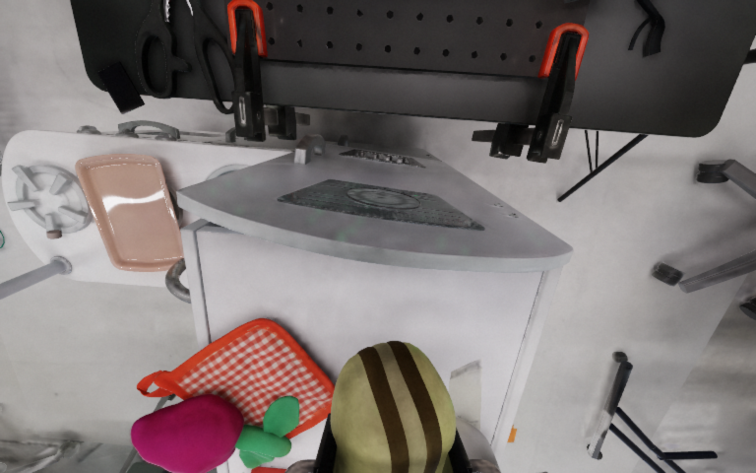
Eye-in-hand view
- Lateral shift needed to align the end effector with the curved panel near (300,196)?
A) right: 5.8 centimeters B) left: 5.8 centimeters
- B)
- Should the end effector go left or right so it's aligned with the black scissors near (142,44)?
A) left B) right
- A)
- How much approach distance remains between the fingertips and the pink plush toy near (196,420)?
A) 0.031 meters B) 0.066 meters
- B)
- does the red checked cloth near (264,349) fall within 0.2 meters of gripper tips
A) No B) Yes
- B)
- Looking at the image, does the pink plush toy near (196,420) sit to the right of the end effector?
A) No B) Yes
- A)
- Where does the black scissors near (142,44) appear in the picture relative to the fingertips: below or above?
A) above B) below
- A)
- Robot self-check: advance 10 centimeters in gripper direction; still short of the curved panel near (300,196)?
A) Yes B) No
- B)
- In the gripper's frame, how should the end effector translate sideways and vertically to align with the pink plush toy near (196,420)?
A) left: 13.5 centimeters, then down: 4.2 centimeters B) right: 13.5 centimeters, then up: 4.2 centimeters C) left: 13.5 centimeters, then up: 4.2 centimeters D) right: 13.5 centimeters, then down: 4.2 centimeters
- A)
